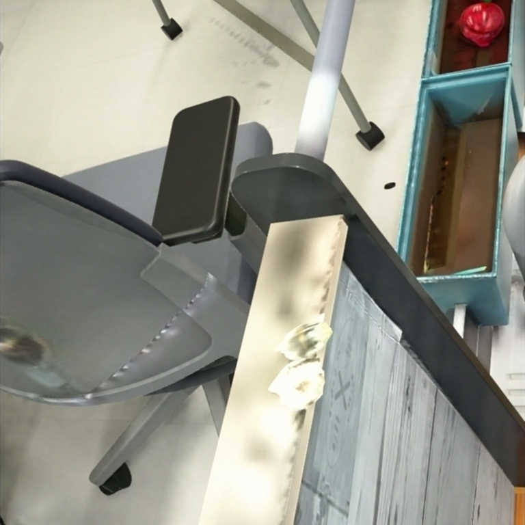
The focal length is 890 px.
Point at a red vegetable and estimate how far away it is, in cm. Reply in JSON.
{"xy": [485, 19], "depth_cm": 98.2}
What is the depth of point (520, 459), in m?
0.790
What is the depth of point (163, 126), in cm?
244.5
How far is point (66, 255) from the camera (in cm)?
103.4
